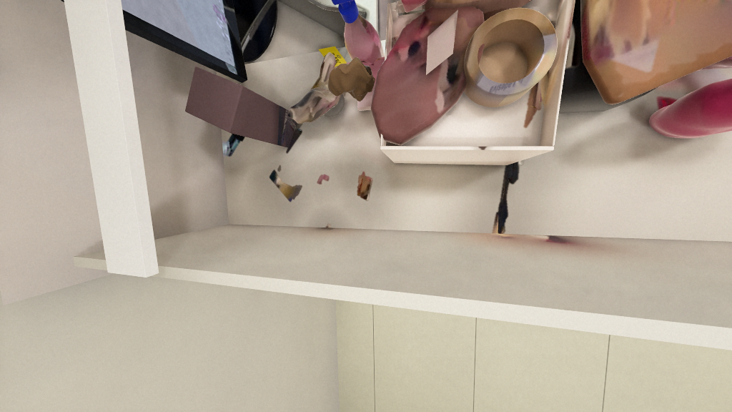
Please work out how wide the mauve box at (211, 103) is. Measure in inches.
3.5 in
